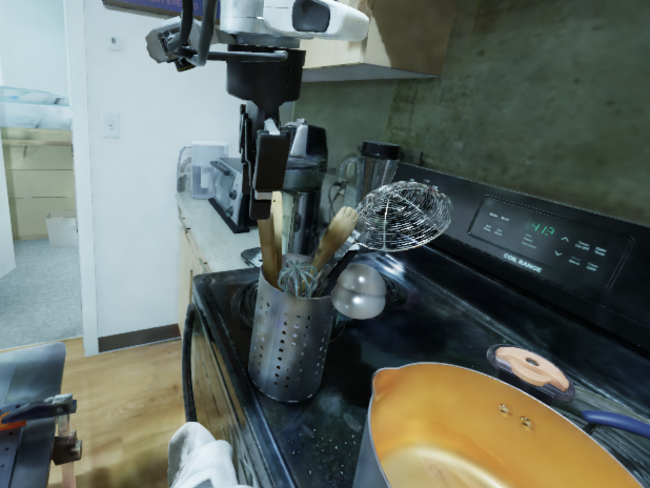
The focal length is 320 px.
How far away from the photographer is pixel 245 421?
48.3cm

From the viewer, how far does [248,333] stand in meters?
0.632

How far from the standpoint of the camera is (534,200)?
28.45 inches

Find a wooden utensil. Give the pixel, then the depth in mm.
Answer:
(338,234), 522 mm

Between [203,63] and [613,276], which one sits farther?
[613,276]

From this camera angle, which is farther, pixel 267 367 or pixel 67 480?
pixel 67 480

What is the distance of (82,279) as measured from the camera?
1.390m

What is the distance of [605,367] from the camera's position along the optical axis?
0.686m

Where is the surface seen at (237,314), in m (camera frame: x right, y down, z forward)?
(-0.194, 0.133, 0.667)

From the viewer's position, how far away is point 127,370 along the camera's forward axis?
156.3 centimetres

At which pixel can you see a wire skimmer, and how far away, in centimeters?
[377,190], 54.4 centimeters

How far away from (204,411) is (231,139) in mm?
1217

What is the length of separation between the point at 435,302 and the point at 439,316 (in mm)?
58

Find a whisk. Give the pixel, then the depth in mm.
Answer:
(297, 268), 419 mm

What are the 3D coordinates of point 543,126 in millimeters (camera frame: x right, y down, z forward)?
(453, -274, 783)

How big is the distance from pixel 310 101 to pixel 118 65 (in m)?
0.876

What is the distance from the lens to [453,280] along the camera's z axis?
0.884 m

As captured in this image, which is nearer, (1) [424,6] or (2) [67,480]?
(2) [67,480]

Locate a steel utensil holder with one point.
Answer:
[300, 391]

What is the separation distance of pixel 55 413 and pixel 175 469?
0.234 metres

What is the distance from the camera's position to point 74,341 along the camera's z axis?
1623 mm
